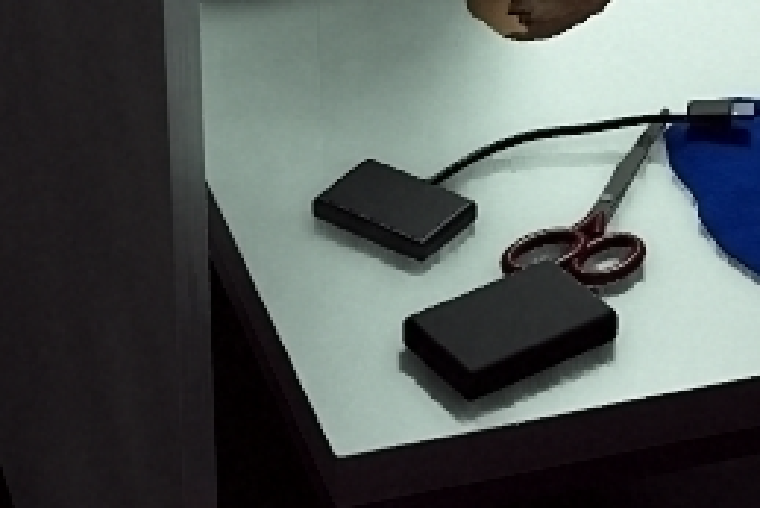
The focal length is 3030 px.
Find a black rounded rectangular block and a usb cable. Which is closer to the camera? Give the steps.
Black rounded rectangular block: at (517, 333), depth ≈ 147.1 cm
Usb cable: at (705, 110), depth ≈ 162.8 cm
Comparison: 147.1 < 162.8
Closer: black rounded rectangular block
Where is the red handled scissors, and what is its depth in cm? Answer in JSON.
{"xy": [603, 204], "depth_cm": 158.8}
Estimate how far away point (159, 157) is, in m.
1.641
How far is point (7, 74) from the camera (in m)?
2.185
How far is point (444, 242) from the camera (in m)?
1.563
